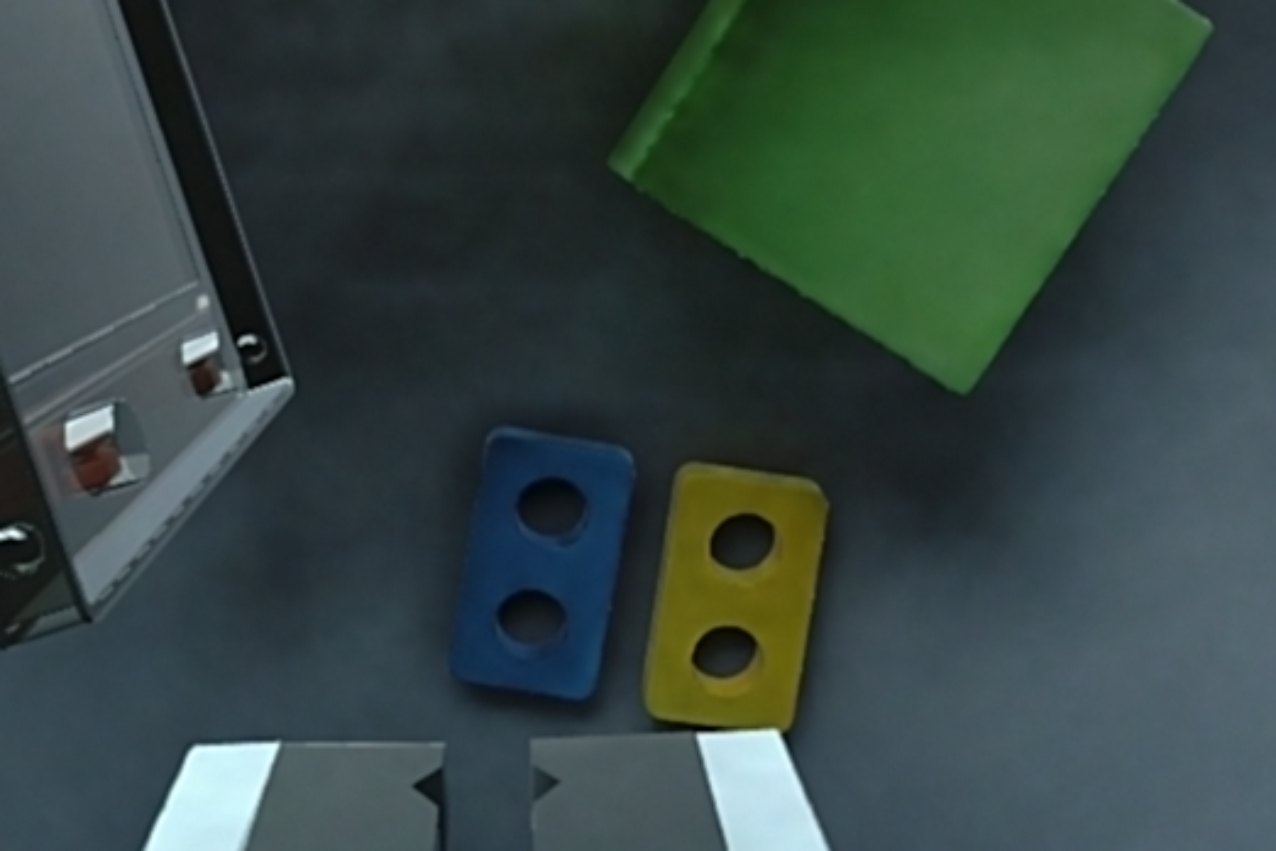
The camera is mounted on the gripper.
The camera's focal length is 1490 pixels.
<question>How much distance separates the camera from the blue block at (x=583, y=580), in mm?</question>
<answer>257 millimetres.</answer>
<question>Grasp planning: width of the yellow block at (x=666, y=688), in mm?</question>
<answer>27 millimetres.</answer>
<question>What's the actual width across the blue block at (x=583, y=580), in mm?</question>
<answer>26 millimetres.</answer>
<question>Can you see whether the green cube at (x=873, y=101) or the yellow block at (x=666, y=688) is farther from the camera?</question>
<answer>The yellow block.</answer>
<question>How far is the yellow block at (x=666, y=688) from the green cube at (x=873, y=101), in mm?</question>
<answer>117 millimetres.</answer>
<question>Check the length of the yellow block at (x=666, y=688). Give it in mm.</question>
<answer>45 millimetres.</answer>
